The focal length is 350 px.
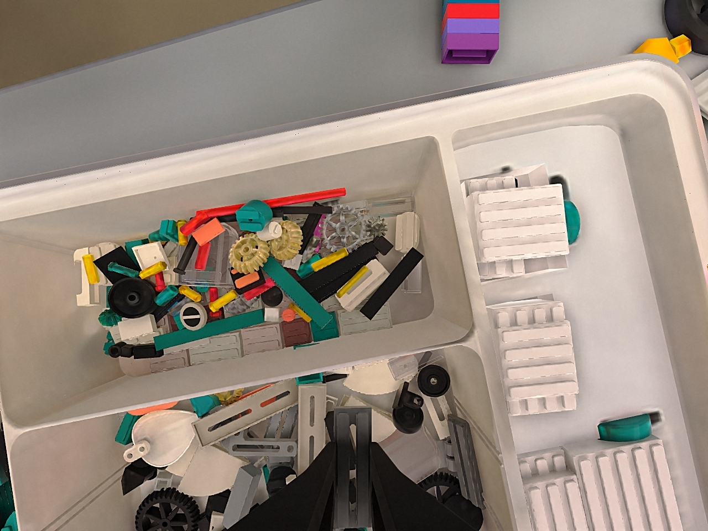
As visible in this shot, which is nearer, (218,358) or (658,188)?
(658,188)

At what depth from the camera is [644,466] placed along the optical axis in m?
0.153

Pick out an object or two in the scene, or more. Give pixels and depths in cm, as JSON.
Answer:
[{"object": "slotted rectangular bar", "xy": [319, 435], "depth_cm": 20.5}, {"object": "dark grey ridged bar", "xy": [461, 430], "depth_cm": 19.3}]

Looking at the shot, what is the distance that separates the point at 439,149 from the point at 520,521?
0.159 m

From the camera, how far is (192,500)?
0.702ft

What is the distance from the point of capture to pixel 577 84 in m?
0.150

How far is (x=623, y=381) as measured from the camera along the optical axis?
0.164 m

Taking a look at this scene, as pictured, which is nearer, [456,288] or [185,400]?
[456,288]

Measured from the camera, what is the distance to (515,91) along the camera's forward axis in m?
0.150

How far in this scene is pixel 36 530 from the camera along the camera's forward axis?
155 mm

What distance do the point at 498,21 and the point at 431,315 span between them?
18.6cm

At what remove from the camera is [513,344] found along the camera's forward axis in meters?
0.153

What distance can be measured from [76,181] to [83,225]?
0.102 ft

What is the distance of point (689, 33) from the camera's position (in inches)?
8.69

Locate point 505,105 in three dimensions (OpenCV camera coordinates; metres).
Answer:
(0.065, -0.069, 0.151)

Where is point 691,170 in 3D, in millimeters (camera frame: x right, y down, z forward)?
(142, -40, 148)

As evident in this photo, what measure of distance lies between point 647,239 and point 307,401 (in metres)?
0.193

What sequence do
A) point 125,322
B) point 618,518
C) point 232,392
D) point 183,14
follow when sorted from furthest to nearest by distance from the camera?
point 183,14 > point 232,392 > point 125,322 > point 618,518
